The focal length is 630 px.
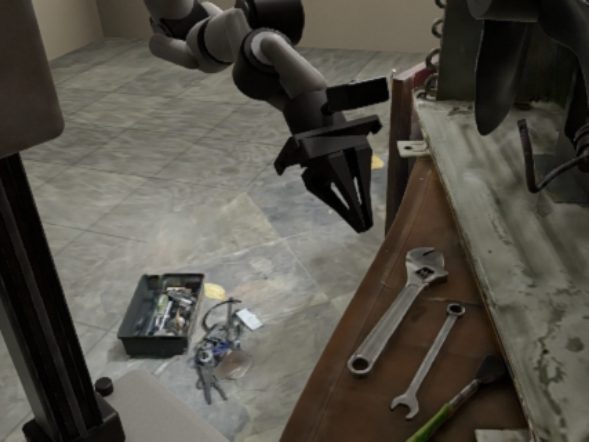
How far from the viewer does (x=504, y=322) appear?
531 millimetres

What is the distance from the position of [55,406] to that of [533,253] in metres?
0.922

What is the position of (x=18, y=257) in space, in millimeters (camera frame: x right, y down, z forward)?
(-447, 59, 1010)

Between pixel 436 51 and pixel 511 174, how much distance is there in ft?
0.801

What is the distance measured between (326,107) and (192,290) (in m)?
1.516

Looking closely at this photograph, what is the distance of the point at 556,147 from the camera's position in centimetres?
78.2

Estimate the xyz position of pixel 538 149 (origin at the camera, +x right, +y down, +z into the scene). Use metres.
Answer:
(0.306, -0.089, 0.797)

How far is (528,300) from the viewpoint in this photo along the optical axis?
0.547 meters

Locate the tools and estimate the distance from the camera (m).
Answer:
(184, 299), 1.973 m

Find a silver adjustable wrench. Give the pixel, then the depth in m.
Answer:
(424,272), 0.608 m

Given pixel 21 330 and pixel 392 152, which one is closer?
pixel 21 330

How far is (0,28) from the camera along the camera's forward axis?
763mm

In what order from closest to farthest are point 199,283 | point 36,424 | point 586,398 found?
point 586,398, point 36,424, point 199,283

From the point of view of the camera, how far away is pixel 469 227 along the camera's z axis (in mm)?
654

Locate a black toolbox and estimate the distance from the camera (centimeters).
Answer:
(137,316), 194.1 centimeters

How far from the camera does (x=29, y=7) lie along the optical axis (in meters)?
0.782

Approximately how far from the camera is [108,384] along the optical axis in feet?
4.675

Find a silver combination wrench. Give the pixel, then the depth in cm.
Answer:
(406,398), 48.2 cm

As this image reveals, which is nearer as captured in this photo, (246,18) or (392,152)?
(246,18)

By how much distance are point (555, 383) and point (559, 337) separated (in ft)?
0.170

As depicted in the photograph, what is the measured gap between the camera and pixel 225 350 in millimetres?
1797
